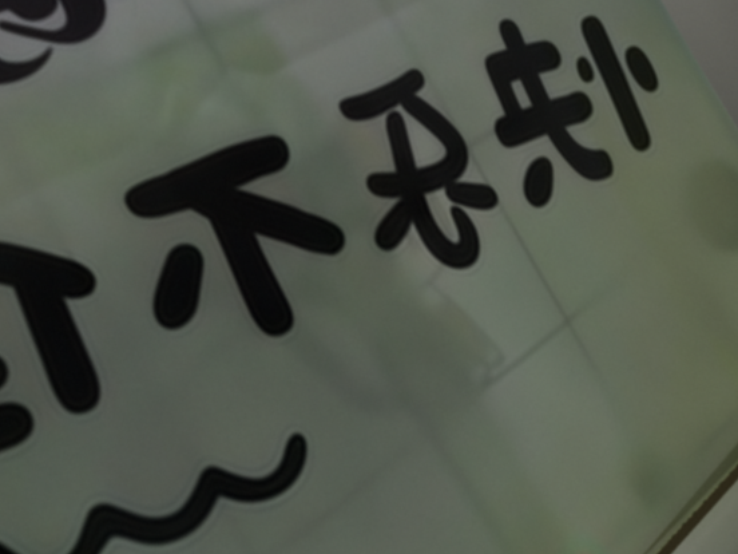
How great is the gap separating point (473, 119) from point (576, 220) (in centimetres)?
8.9

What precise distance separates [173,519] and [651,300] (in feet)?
1.078

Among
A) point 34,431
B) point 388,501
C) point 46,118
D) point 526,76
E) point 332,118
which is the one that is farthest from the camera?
point 526,76

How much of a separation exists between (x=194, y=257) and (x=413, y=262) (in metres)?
0.122

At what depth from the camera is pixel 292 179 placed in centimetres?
55.1

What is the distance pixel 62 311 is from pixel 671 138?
41.4 cm

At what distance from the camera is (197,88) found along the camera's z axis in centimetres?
53.5

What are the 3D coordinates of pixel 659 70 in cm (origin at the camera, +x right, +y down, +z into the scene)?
(19.4, -13.8, 70.9)

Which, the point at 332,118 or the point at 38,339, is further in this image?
the point at 332,118

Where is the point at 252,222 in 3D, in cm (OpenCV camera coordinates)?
(-5.8, -2.7, 53.6)

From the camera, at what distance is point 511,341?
594 millimetres

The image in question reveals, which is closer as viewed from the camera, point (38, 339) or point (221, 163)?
point (38, 339)

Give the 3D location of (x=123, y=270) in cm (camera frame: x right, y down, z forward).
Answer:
(-11.2, -0.3, 49.8)

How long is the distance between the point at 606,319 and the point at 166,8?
0.304 meters

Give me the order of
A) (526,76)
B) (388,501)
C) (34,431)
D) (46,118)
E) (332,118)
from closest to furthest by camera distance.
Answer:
(34,431) → (46,118) → (388,501) → (332,118) → (526,76)

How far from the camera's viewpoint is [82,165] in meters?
0.501

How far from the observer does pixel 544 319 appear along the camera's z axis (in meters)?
0.611

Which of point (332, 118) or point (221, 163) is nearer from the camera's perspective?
point (221, 163)

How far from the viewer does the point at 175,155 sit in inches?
20.65

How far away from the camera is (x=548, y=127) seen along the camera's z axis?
2.142 feet

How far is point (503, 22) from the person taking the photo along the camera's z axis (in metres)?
0.657

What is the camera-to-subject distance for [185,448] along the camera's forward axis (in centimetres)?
49.2
